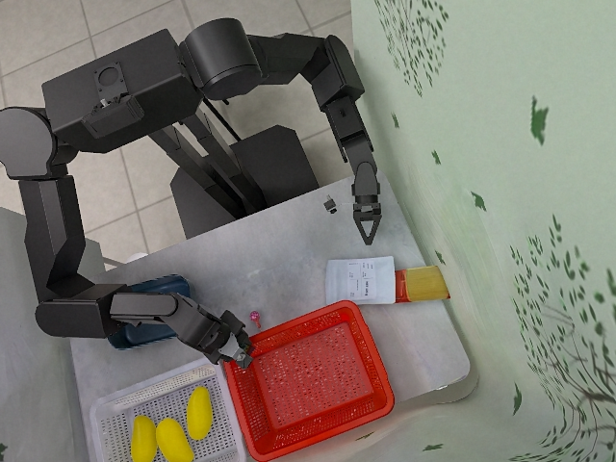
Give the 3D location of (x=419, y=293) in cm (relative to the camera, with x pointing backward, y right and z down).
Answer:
(-102.6, 28.1, 15.7)

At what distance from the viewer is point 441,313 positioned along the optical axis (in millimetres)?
1027

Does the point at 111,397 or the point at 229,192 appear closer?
the point at 111,397

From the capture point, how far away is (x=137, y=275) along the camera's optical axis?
1.18 m

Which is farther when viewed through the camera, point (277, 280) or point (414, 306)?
point (277, 280)

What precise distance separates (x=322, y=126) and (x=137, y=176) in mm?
1005

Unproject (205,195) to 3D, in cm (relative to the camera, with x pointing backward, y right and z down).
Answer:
(-176.2, -44.5, -15.2)

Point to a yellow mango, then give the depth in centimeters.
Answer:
(174, 445), 98.6 centimeters

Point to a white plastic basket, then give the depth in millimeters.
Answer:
[106, 409], 1011 millimeters

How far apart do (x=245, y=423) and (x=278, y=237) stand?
47.9 centimetres

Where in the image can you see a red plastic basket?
(379, 397)

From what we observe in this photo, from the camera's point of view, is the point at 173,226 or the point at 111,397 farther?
the point at 173,226

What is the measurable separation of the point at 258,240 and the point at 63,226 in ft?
1.60

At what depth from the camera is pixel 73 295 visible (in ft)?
2.84

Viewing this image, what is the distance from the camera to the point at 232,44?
2.406 ft

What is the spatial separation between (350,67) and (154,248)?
140.4 cm

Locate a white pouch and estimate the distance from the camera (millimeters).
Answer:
(372,283), 1045 millimeters

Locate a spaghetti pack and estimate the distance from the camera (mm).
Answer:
[429, 276], 1033 mm

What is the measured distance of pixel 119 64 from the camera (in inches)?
29.16

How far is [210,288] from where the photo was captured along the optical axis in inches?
44.71

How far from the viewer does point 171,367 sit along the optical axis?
109.3 cm

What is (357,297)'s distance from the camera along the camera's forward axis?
1046 mm
